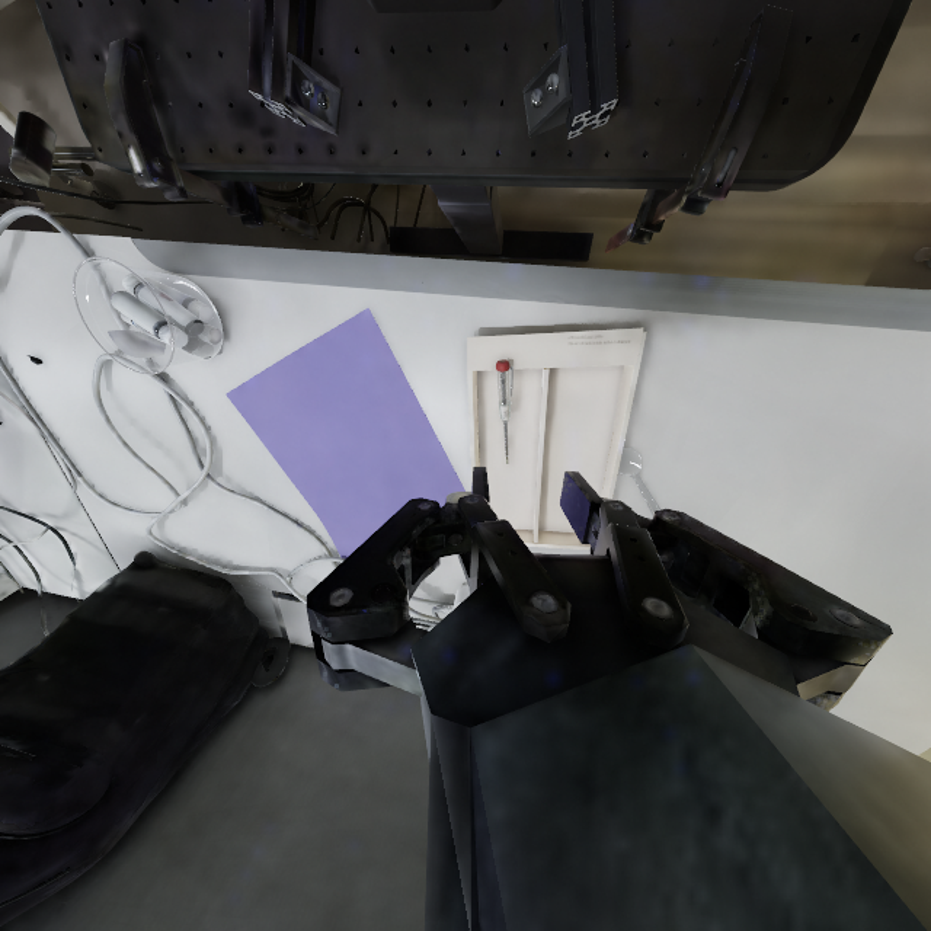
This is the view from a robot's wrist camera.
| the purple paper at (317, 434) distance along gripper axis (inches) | 10.5 |
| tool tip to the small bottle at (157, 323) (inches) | 17.5 |
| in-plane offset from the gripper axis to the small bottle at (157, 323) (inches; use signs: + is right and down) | [-14.9, -3.7] |
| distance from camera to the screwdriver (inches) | 12.7 |
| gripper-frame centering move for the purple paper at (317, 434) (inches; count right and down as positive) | [-9.9, 2.0] |
